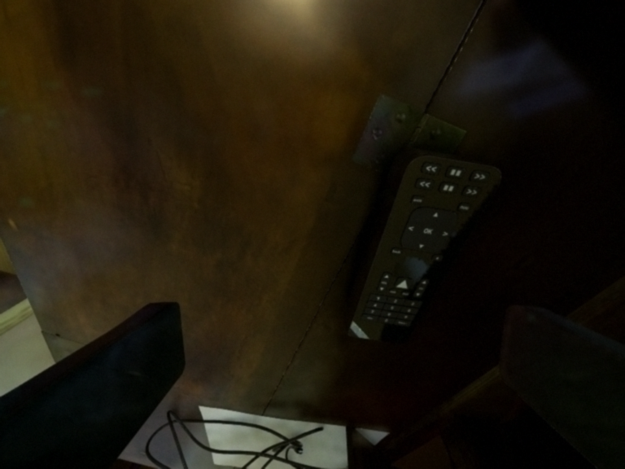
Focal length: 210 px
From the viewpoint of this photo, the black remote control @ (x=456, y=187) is 12.5 centimeters away.
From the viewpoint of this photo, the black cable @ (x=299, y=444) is 32.8 centimeters away.
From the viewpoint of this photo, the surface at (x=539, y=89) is 12.3 centimeters away.
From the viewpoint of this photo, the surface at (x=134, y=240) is 20.3 centimeters away.
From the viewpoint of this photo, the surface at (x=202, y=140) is 15.3 centimeters away.
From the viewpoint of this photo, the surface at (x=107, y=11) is 12.4 centimeters away.
